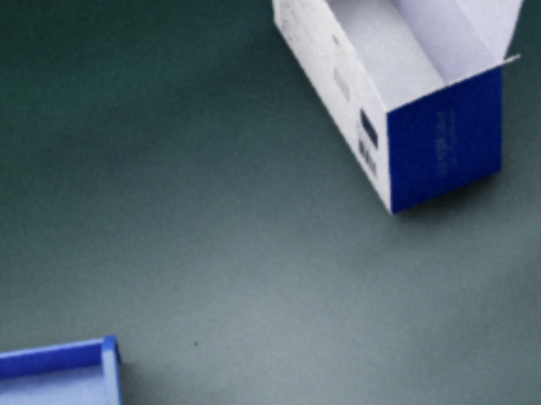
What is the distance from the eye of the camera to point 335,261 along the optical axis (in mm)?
1411

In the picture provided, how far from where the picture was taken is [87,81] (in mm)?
1507

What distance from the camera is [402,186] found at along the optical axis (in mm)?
1410

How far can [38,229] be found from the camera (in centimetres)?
144.0

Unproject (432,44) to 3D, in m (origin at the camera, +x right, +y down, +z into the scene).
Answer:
(0.100, -0.098, 1.474)

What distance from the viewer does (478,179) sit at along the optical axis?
4.717 ft

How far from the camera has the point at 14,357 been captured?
4.452ft

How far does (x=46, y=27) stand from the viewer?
1536mm

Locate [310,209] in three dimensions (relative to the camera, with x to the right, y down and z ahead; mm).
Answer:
(24, 4, 1435)

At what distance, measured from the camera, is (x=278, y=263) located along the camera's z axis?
4.636 feet

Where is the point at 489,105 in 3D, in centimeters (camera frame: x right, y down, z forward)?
(12.7, -5.6, 138.6)

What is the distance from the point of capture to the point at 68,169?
1.466 m
